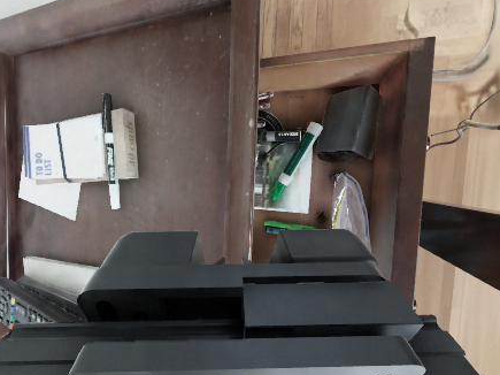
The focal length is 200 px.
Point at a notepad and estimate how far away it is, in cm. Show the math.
Pixel: (85, 160)
Edges: (61, 120), (67, 183)
Span in the image = √((67 - 61)² + (183 - 120)²) = 63 px
Physical span ≈ 8.0 cm
Depth = focal length × physical span / span in the image = 200 × 8.0 / 63 = 25.4 cm
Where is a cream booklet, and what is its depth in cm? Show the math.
Pixel: (38, 269)
Edges: (56, 288), (61, 261)
Span in the image = √((61 - 56)² + (288 - 261)²) = 27 px
Physical span ≈ 4.1 cm
Depth = focal length × physical span / span in the image = 200 × 4.1 / 27 = 30.4 cm
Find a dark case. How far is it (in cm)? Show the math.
Pixel: (353, 109)
Edges: (343, 161), (354, 88)
Span in the image = √((354 - 343)² + (161 - 88)²) = 74 px
Physical span ≈ 9.0 cm
Depth = focal length × physical span / span in the image = 200 × 9.0 / 74 = 24.3 cm
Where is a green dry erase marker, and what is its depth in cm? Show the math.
Pixel: (292, 165)
Edges: (282, 182), (318, 123)
Span in the image = √((318 - 282)² + (182 - 123)²) = 69 px
Physical span ≈ 9.2 cm
Depth = focal length × physical span / span in the image = 200 × 9.2 / 69 = 26.7 cm
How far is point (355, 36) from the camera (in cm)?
74.5
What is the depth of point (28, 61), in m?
0.308
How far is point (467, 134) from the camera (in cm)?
66.0
